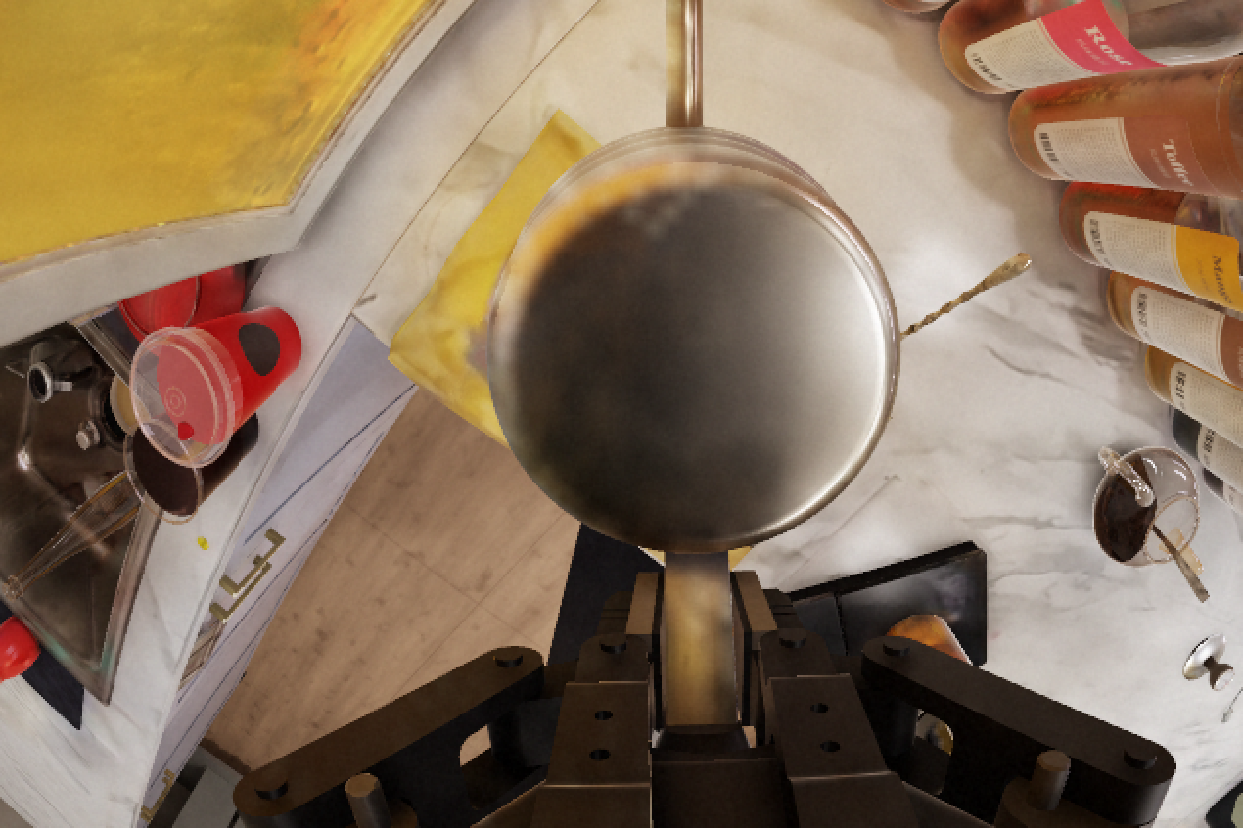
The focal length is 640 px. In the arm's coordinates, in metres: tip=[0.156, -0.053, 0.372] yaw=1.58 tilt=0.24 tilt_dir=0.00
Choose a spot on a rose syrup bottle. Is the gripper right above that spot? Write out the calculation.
Rose syrup bottle: pixel (1195, 14)
Where the gripper would land: (681, 333)
Offset right in the image ≈ 0.189 m
Offset up in the image ≈ 0.184 m
Image right, in the arm's axes = (cos(yaw), sin(yaw)) = (cos(1.58), sin(1.58)) = (-0.009, 1.000)
Image up, in the arm's axes = (-sin(yaw), cos(yaw)) = (-1.000, -0.009)
Move = offset right × image right + offset up × image up = 0.189 × (-0.009, 1.000) + 0.184 × (-1.000, -0.009) = (-0.186, 0.187) m
New position = tip + move = (0.156, -0.053) + (-0.186, 0.187) = (-0.030, 0.134) m
Distance to move = √((-0.186)² + 0.187²) = 0.264 m
Lined up (within 0.02 m)? 0.264 ≥ 0.02, so no
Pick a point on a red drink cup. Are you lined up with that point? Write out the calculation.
Red drink cup: pixel (241, 341)
Where the gripper would land: (681, 333)
Offset right in the image ≈ -0.280 m
Offset up in the image ≈ 0.033 m
Image right, in the arm's axes = (cos(yaw), sin(yaw)) = (cos(1.58), sin(1.58)) = (-0.009, 1.000)
Image up, in the arm's axes = (-sin(yaw), cos(yaw)) = (-1.000, -0.009)
Move = offset right × image right + offset up × image up = -0.280 × (-0.009, 1.000) + 0.033 × (-1.000, -0.009) = (-0.030, -0.280) m
New position = tip + move = (0.156, -0.053) + (-0.030, -0.280) = (0.126, -0.333) m
Distance to move = √((-0.030)² + (-0.280)²) = 0.282 m
Lined up (within 0.02 m)? 0.282 ≥ 0.02, so no
